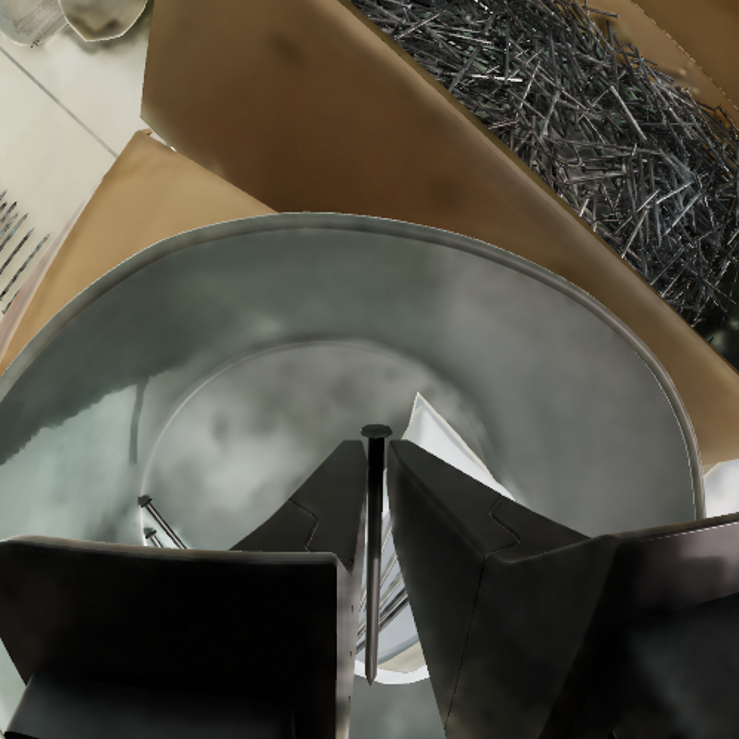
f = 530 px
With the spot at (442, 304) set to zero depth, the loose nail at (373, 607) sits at -6 cm.
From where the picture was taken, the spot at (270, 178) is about 28 cm away.
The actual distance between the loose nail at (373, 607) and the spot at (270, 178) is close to 24 cm.
